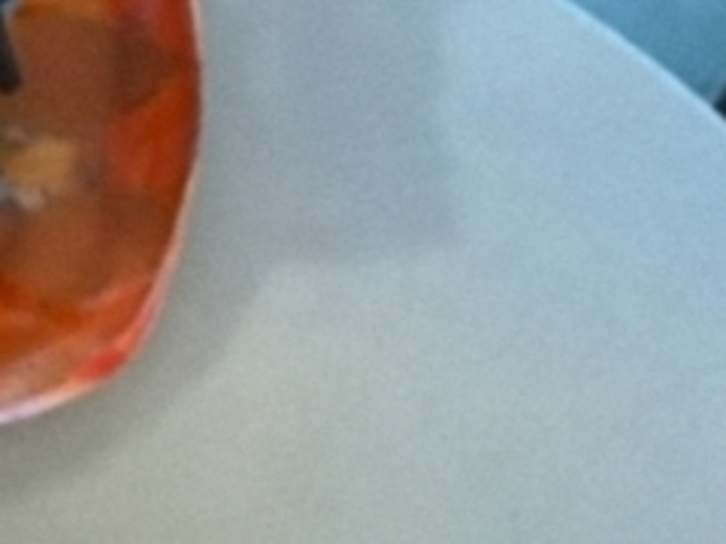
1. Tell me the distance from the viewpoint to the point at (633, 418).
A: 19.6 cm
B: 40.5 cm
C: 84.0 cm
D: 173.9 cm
C: 84.0 cm
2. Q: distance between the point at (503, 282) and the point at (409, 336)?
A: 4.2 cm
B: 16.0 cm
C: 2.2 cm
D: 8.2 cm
A: 4.2 cm
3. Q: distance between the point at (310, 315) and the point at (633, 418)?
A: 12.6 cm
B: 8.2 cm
A: 12.6 cm
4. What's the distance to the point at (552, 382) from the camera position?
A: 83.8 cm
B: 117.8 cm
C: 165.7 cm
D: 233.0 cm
A: 83.8 cm
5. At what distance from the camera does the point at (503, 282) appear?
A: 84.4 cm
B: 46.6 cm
A: 84.4 cm
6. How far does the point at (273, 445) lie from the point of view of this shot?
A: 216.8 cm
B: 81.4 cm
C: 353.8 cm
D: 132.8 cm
B: 81.4 cm
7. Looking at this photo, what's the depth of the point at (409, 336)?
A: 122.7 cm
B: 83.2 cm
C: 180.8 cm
B: 83.2 cm
